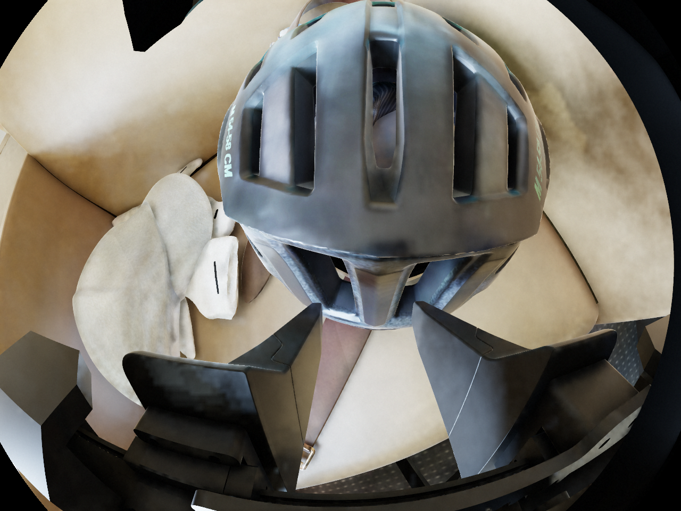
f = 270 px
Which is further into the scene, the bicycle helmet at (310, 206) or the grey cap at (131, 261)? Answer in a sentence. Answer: Between the grey cap at (131, 261) and the bicycle helmet at (310, 206), the one that lies farther from the camera is the grey cap.
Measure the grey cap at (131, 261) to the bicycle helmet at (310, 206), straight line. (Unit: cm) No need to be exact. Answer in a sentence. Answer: Measured point to point, the grey cap at (131, 261) and the bicycle helmet at (310, 206) are 25 centimeters apart.
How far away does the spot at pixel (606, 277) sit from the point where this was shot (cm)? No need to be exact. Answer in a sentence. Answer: The spot at pixel (606, 277) lies at roughly 18 centimeters from the camera.
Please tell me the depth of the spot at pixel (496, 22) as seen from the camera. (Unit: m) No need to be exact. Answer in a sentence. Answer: The spot at pixel (496, 22) has a depth from the camera of 0.14 meters.
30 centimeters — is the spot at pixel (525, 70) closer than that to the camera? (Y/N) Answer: Y
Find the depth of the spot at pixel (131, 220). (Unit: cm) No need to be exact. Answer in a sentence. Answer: Relative to the camera, the spot at pixel (131, 220) sits at a depth of 25 centimeters.
